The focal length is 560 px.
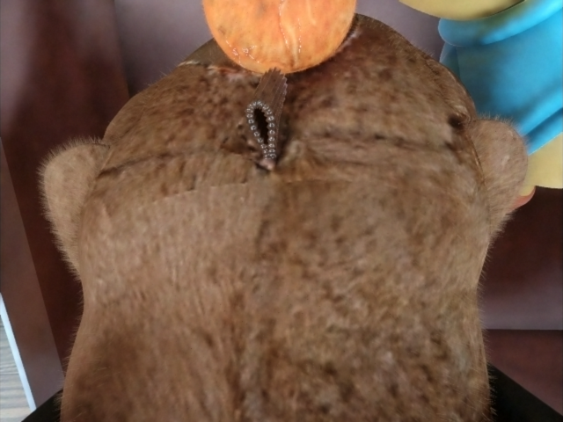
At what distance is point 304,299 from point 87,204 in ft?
0.11

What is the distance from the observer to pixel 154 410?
6.4cm

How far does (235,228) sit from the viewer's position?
0.06 metres

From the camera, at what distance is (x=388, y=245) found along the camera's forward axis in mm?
64

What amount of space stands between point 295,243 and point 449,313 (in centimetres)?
2.4

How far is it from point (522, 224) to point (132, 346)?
0.539 feet

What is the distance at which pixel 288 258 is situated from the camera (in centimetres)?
6.3

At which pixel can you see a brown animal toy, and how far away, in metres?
(317, 149), 0.068 metres

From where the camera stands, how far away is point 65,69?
5.47 inches

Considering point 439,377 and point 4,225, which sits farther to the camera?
point 4,225

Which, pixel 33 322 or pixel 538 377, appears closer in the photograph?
pixel 33 322

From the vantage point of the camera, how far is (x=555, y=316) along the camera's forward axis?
0.21 metres

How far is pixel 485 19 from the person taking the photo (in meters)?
0.14

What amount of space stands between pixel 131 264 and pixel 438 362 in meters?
0.04

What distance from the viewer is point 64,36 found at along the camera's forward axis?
138mm

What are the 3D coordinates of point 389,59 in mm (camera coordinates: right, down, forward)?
(15, -21, 77)

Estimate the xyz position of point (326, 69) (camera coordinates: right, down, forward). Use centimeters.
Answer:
(0.6, -1.9, 7.4)
